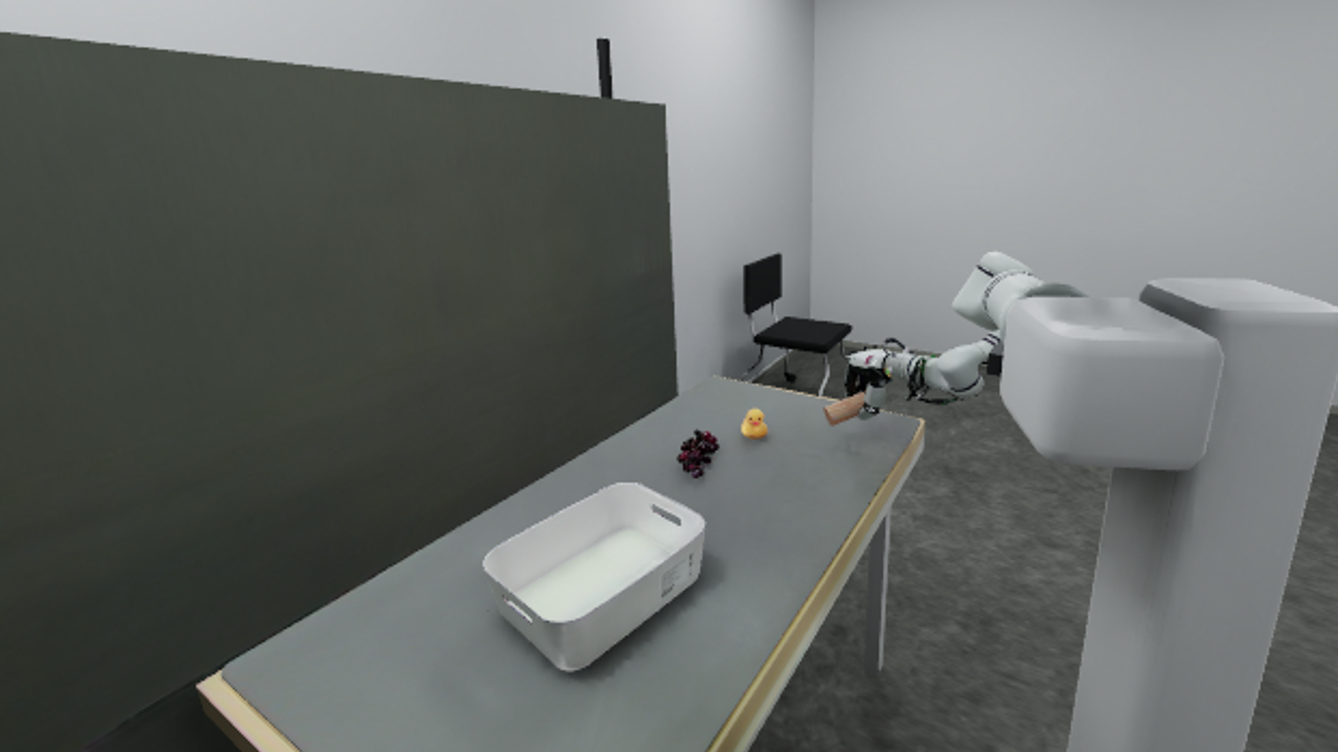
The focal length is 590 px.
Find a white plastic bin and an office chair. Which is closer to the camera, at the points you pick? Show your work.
White plastic bin: pixel (625, 576), depth ≈ 93.6 cm
Office chair: pixel (757, 281), depth ≈ 318.2 cm
Comparison: 93.6 < 318.2
Closer to the camera: white plastic bin
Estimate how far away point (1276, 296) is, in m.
0.549
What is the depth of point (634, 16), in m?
2.380
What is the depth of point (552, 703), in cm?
72.3
